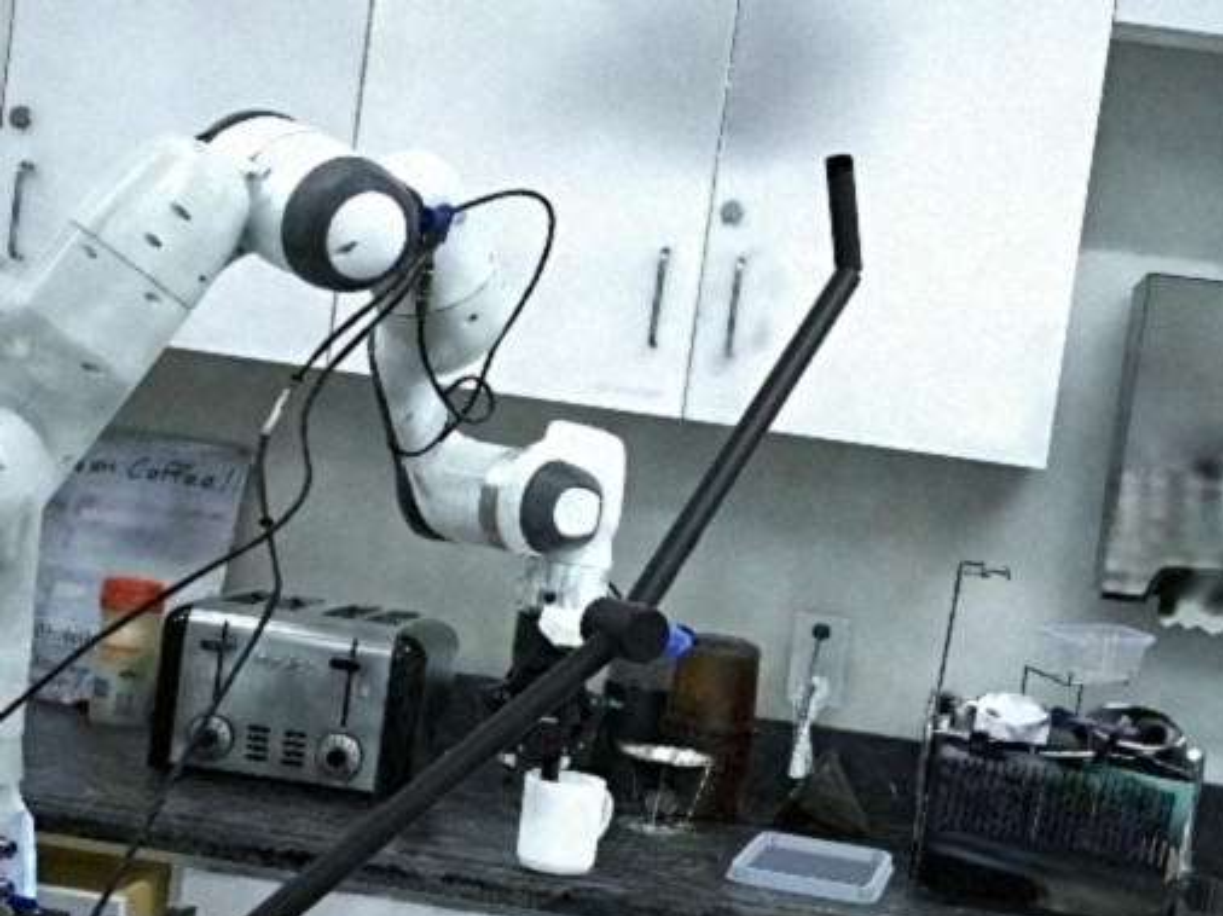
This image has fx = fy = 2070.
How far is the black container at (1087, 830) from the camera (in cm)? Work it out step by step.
Physical size ≈ 26.0 cm
Edge pixels: (926, 804), (1181, 846)
Size in the image = √((1181 - 926)² + (846 - 804)²) = 258 px
Distance from the camera = focal length × physical size / size in the image = 2070 × 26.0 / 258 = 208.6 cm
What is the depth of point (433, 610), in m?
2.635
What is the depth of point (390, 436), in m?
1.887
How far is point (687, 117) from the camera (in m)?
2.245
